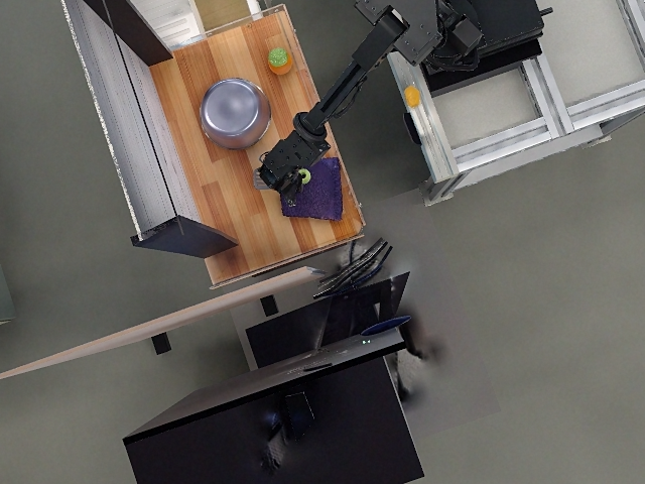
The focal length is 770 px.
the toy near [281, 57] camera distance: 1.2 m
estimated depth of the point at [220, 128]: 1.2 m
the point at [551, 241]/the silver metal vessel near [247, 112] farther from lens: The point at [551, 241]
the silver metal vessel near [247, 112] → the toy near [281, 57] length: 0.1 m
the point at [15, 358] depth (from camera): 1.8 m
